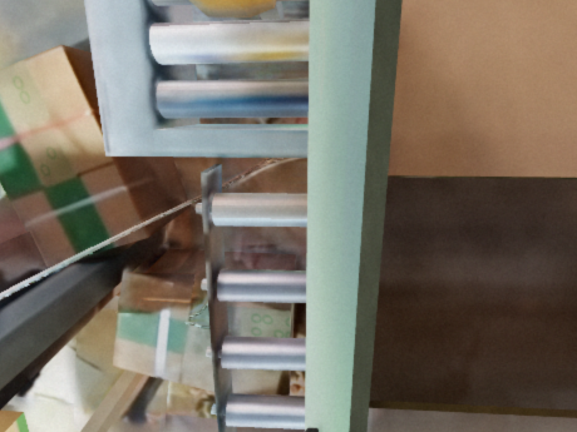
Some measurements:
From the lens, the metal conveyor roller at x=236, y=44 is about 22.0 centimeters away.
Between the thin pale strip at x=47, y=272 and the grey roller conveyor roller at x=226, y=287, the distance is 43.0 centimeters.
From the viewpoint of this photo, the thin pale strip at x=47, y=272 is 54.2 centimeters away.
